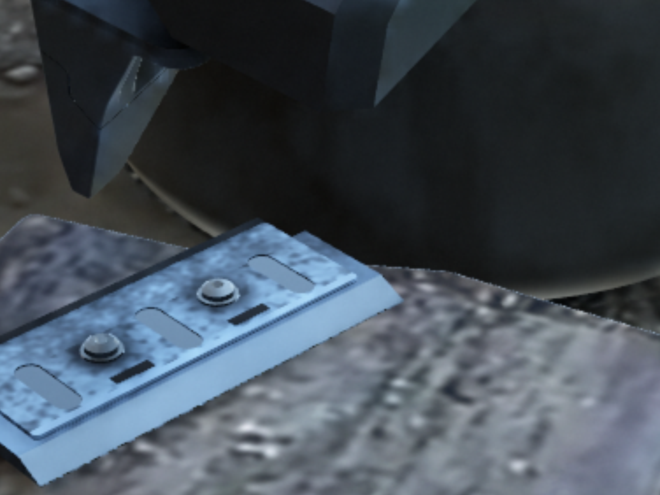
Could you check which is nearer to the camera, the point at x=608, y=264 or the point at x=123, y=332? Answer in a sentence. The nearer one is the point at x=123, y=332.
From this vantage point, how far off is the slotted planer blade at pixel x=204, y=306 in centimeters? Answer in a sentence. I'd estimate 39.9 centimeters.
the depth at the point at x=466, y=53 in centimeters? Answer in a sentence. The point at x=466, y=53 sits about 44.9 centimeters away.
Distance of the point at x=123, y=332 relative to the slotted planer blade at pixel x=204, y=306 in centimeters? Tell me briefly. Best guess: 1.6 centimeters.
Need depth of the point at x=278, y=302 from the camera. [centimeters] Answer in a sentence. That's 39.9 centimeters.
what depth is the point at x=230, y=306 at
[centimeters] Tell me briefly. Roughly 39.8 centimeters from the viewpoint.
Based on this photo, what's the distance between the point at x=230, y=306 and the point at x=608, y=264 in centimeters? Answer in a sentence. I get 12.3 centimeters.
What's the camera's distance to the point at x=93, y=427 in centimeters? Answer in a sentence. It's 37.0 centimeters away.
